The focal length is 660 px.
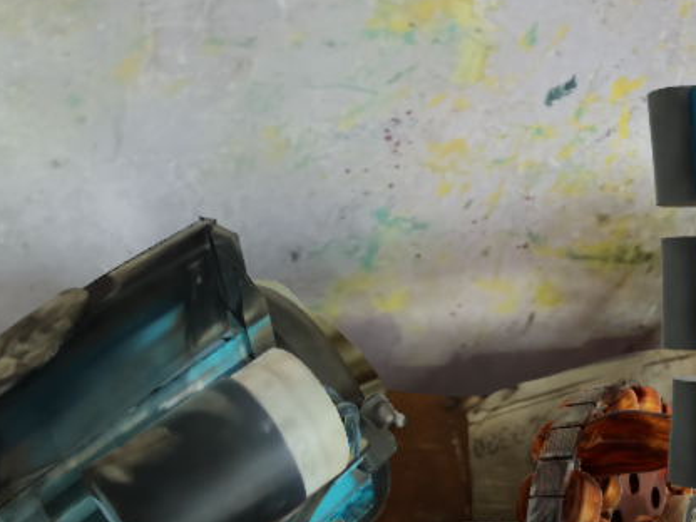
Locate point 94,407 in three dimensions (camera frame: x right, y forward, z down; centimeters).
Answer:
(-7.9, 18.9, 4.3)

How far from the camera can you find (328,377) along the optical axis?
222 millimetres

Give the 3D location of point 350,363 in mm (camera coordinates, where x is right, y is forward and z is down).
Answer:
(1, 266, 42)

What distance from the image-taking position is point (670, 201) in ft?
0.402

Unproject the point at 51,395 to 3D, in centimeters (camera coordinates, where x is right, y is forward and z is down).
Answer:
(-8.4, 17.0, 3.6)

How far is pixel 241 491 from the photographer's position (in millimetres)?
147

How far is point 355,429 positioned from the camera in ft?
0.589

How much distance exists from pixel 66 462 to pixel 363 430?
3.93 inches

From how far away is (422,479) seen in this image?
33.8 centimetres

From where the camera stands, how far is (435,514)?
0.320 metres

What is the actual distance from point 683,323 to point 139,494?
124mm

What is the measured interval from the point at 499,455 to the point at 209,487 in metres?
0.231

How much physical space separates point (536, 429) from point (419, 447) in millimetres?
66

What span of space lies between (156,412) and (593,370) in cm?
25.1

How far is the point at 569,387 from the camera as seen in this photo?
1.149 feet

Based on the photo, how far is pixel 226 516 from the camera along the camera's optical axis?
145 mm

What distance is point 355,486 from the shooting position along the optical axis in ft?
0.721
